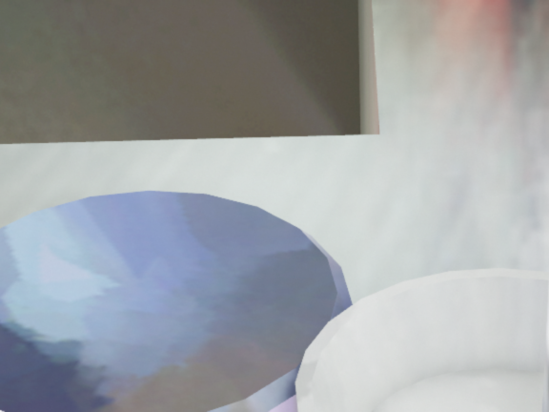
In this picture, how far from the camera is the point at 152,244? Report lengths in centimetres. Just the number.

47.5

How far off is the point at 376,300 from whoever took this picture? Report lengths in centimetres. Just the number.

44.4

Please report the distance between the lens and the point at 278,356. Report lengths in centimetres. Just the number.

42.7

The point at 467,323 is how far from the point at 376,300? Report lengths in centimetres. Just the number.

2.8

